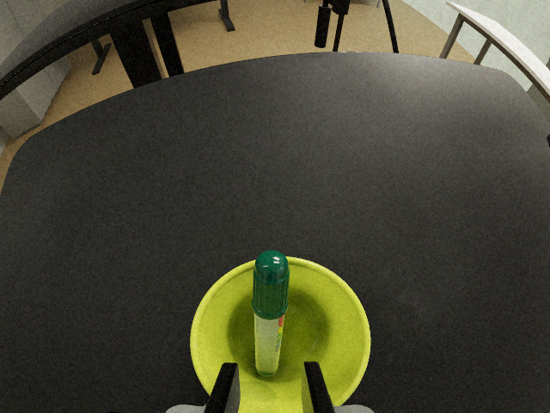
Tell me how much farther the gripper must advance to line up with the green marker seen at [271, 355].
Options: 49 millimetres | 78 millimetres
49 millimetres
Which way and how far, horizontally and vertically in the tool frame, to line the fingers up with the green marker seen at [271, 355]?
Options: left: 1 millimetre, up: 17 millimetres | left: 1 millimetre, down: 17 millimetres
left: 1 millimetre, down: 17 millimetres
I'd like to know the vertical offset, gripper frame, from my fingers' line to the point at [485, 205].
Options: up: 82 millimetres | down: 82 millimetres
up: 82 millimetres
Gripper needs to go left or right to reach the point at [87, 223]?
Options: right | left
left
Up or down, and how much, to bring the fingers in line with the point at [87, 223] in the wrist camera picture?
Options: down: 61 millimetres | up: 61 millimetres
up: 61 millimetres
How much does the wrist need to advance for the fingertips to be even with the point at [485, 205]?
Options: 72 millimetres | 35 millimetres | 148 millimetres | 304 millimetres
148 millimetres
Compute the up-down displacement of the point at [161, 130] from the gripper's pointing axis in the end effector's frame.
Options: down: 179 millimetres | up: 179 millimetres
up: 179 millimetres
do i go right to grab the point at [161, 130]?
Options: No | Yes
No
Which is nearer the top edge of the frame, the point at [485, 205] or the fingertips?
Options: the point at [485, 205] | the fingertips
the point at [485, 205]
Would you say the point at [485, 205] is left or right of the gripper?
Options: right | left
right
